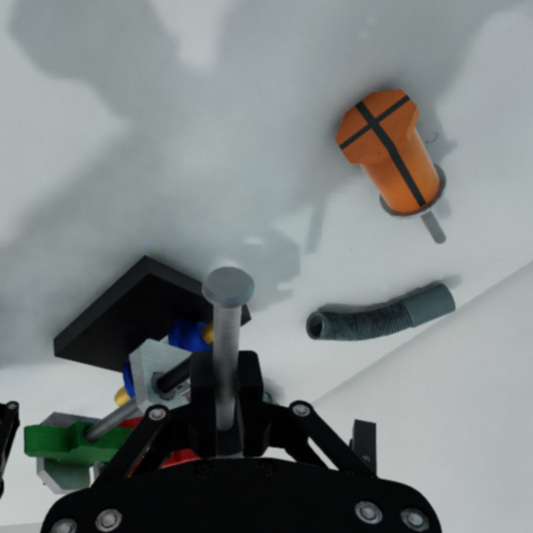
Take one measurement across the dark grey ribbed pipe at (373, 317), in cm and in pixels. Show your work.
Physical size ≈ 13.2 cm
Edges: (307, 333), (453, 300)
Size in the image = sqrt((453 - 307)^2 + (333 - 300)^2) = 150 px
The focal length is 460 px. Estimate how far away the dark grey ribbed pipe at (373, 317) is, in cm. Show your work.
Depth = focal length * physical size / size in the image = 460 * 13.2 / 150 = 40.5 cm
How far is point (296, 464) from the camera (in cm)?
11.7
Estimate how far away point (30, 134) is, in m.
0.222
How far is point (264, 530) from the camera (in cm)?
10.3
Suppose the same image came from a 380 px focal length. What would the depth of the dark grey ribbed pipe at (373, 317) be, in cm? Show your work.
Depth = focal length * physical size / size in the image = 380 * 13.2 / 150 = 33.4 cm
